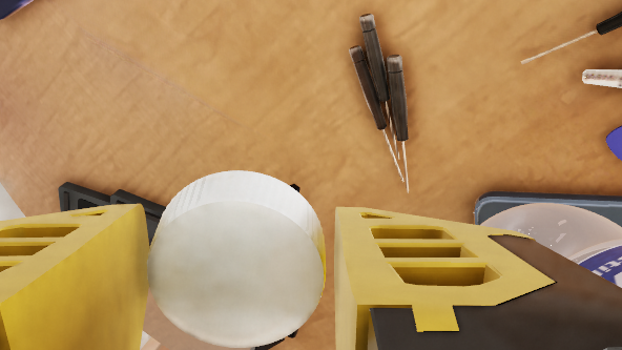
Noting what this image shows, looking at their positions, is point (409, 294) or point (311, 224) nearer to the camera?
point (409, 294)

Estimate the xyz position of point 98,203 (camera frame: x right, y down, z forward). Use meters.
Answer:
(-0.150, 0.020, 0.489)

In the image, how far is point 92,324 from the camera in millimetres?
89

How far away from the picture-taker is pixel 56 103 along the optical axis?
472 mm

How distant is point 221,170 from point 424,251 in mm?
366

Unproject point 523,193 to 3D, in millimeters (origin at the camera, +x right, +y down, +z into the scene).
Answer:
(114, 10, 374)

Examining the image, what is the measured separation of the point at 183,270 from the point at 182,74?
322 millimetres

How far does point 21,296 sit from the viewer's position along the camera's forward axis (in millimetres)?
66

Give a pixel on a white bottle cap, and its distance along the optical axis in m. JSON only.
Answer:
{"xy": [256, 238], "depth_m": 0.114}

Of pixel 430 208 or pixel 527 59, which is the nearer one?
pixel 527 59

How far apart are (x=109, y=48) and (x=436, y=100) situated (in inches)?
8.12

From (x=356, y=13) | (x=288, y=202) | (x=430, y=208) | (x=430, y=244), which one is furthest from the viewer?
(x=430, y=208)

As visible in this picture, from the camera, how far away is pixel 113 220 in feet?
0.339

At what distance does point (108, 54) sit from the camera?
0.437 meters

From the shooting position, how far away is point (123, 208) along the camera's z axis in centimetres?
11.4

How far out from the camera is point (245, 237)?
113 mm

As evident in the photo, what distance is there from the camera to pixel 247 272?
0.117 meters

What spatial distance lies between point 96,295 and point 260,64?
0.320m
